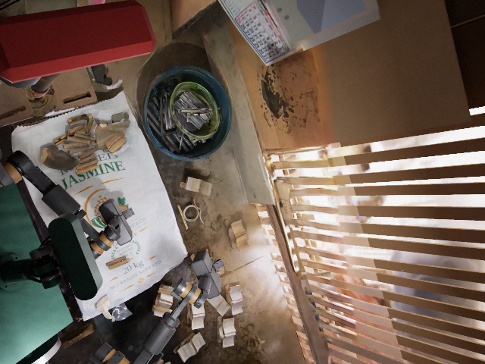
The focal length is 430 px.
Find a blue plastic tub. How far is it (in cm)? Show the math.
Position in the image: (224, 124)
Edge pixels: (187, 65), (187, 160)
Span in pixels = 160 − 65 = 95 px
Physical span ≈ 36.1 cm
Distance from the camera = focal length × physical span ÷ span in pixels = 430 × 36.1 ÷ 95 = 163.4 cm
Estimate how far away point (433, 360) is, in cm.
142.4
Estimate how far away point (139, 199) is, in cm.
159.4
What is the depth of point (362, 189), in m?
1.404
